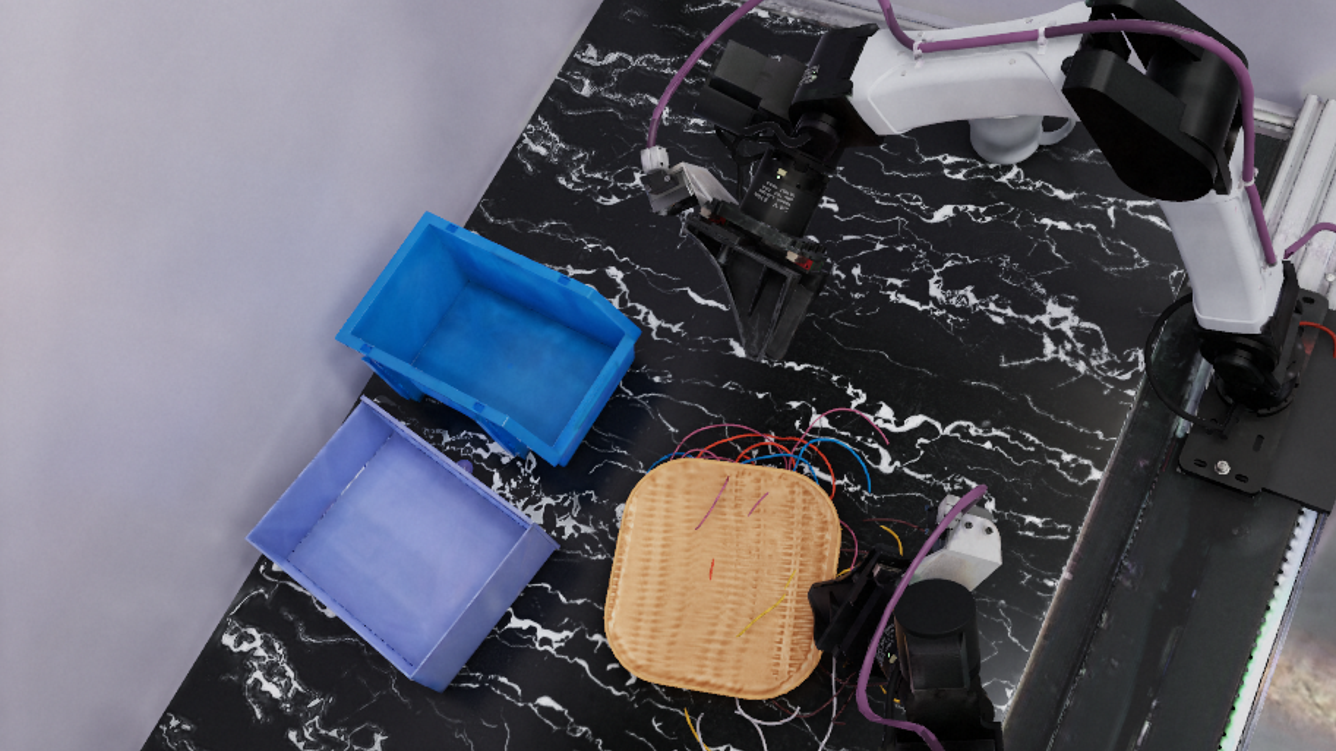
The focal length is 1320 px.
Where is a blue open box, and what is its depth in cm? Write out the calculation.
Location: (533, 385)
Endpoints: (377, 277), (606, 401)
Span in pixels = sqrt((606 - 377)^2 + (401 - 277)^2) = 260 px
True span ≈ 24.9 cm
Depth = focal length * true span / span in pixels = 1320 * 24.9 / 260 = 126.4 cm
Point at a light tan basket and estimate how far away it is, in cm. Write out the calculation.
Location: (685, 622)
Endpoints: (703, 690), (742, 464)
Span in pixels = sqrt((742 - 703)^2 + (690 - 464)^2) = 229 px
True span ≈ 19.9 cm
Depth = focal length * true span / span in pixels = 1320 * 19.9 / 229 = 114.7 cm
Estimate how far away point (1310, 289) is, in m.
1.186
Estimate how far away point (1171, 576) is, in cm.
110.1
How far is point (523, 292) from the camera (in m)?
1.295
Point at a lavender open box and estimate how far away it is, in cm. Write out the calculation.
Location: (388, 501)
Endpoints: (308, 462), (498, 619)
Span in pixels = sqrt((498 - 308)^2 + (619 - 462)^2) = 246 px
True span ≈ 23.7 cm
Depth = focal length * true span / span in pixels = 1320 * 23.7 / 246 = 127.2 cm
